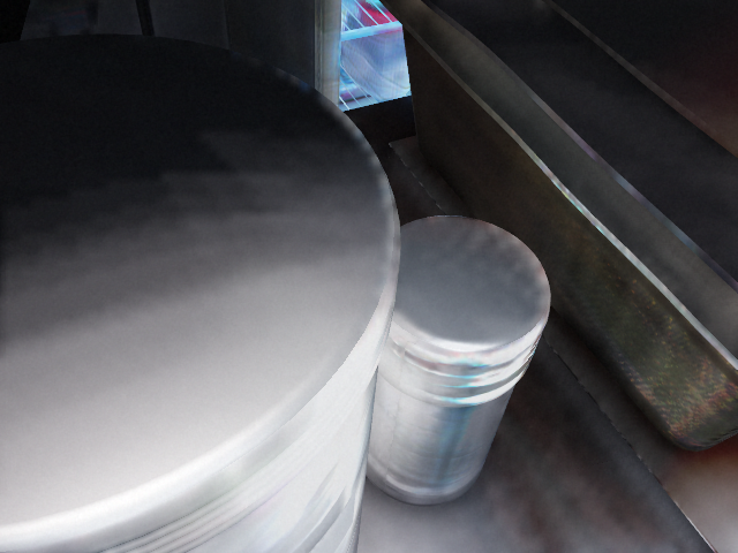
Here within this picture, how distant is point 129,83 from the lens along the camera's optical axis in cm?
14.4

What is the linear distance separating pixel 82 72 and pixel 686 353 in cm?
20.1

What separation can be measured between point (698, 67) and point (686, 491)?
0.500 ft

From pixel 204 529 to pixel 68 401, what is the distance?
2.6 cm

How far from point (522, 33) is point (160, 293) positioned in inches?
7.09

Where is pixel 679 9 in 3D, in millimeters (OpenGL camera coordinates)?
(107, 92, -233)

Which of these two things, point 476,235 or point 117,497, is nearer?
point 117,497

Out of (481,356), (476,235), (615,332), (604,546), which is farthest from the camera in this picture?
(615,332)

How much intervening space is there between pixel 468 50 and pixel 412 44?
8.5cm

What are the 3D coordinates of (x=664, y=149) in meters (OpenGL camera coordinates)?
(0.087, 0.037, -0.199)

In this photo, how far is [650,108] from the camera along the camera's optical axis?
0.686 feet

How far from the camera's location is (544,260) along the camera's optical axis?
0.296 metres

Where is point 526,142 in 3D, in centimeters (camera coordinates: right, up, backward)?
(5.0, 4.3, -21.5)

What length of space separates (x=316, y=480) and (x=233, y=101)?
0.078 m

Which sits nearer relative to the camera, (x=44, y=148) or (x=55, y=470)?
(x=55, y=470)

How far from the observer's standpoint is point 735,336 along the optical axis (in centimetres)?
16.6

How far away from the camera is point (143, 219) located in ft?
0.382

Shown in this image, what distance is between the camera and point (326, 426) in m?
0.104

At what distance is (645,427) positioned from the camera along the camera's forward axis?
0.271m

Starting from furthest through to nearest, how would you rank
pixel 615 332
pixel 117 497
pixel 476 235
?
pixel 615 332
pixel 476 235
pixel 117 497

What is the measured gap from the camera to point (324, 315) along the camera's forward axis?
106mm

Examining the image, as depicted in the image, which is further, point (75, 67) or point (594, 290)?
point (594, 290)

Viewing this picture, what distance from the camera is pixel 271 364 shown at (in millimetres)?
99
